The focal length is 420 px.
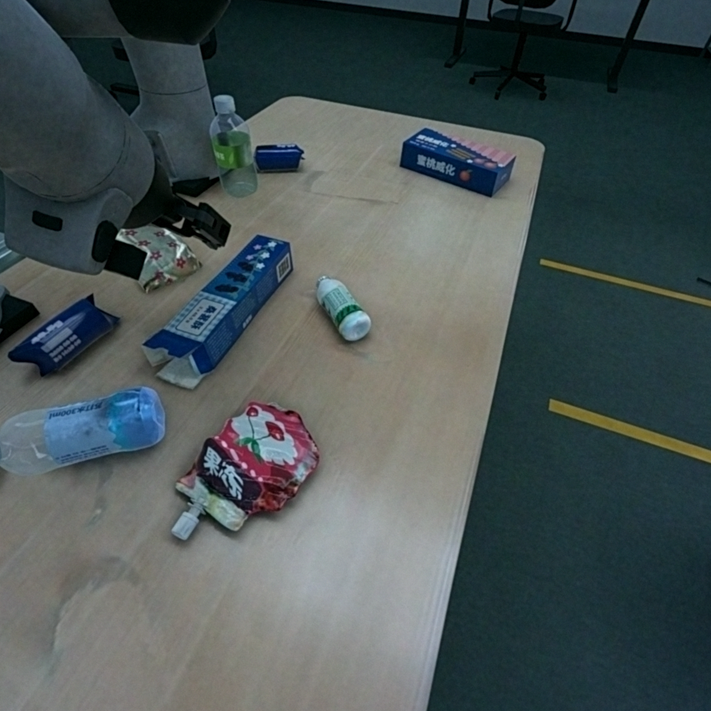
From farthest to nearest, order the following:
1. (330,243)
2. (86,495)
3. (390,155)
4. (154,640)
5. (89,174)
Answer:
(390,155) > (330,243) > (86,495) > (154,640) > (89,174)

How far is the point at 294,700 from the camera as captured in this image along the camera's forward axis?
1.015 feet

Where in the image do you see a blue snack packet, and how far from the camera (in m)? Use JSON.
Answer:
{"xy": [54, 341], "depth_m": 0.479}

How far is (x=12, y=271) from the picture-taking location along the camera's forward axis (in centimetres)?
61.6

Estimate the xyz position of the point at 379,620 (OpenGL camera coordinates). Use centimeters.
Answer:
(2.0, -21.3, -34.1)

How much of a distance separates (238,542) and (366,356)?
249 mm

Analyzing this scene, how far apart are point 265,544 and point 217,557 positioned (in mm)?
41

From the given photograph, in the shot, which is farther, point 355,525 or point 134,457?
point 134,457

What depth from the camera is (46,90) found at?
8.59 inches

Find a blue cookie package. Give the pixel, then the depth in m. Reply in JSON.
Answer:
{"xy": [255, 267], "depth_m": 0.556}

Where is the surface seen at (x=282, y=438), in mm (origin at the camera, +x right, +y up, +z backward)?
(-71, -81, -414)

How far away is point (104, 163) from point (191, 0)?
0.372ft

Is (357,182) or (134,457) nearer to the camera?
(134,457)

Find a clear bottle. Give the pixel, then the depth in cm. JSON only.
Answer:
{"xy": [123, 429], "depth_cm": 39.5}

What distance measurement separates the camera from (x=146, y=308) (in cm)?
57.1

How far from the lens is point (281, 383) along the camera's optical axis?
19.43 inches

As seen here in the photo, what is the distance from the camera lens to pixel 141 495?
1.329 ft

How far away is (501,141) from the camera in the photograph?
0.961m

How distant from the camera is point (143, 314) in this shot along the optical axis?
56.4 centimetres

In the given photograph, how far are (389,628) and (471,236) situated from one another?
58.0cm
